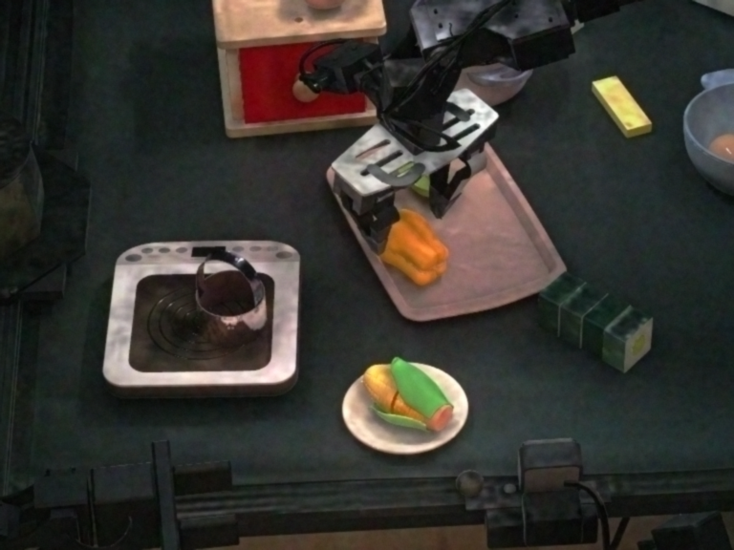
[INFO] the toy vegetable near 399,395 size along longest axis (m): 0.08
[INFO] estimated width of the toy vegetable near 399,395 (m): 0.05
[INFO] the yellow block near 625,112_width (m): 0.03
[INFO] the dark green block near 617,350 width estimate (m): 0.05
[INFO] viewer distance to the green sushi slice near 592,335 (m): 1.93
